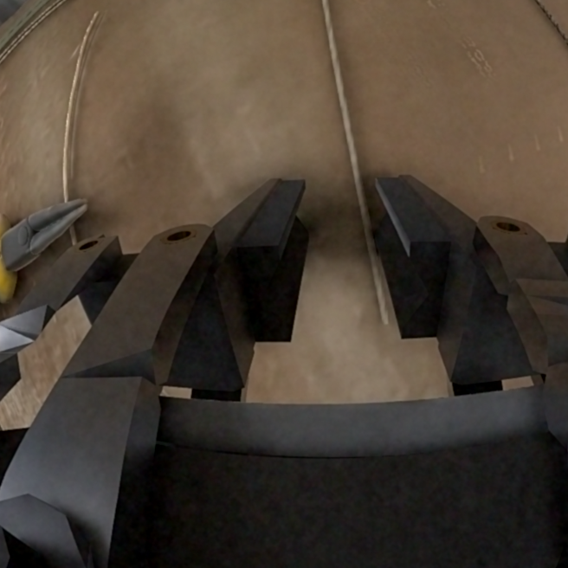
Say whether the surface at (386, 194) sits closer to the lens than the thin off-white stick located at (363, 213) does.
Yes
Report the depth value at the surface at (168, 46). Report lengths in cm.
11.7
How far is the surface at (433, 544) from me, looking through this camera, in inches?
0.5
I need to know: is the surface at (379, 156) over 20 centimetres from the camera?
No
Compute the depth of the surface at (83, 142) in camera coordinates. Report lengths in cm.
12.7
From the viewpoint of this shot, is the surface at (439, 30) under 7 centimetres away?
No
